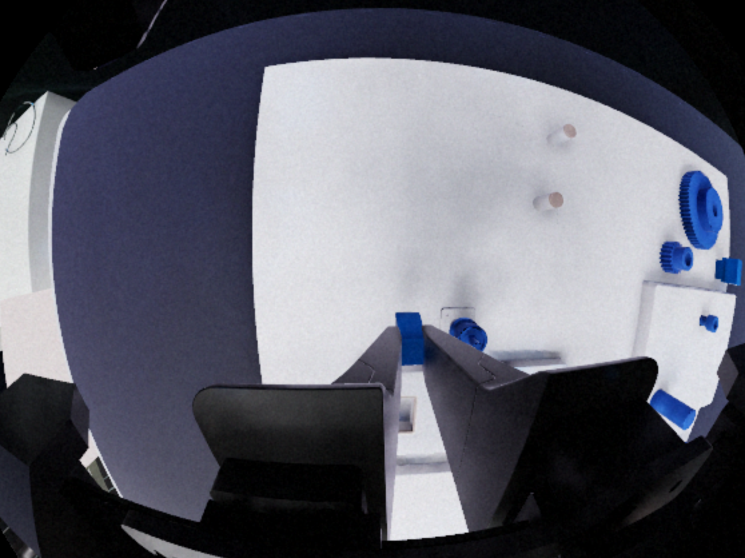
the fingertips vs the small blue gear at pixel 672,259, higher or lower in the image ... Lower.
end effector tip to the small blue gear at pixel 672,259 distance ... 18.7 cm.
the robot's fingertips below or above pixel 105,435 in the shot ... Above.
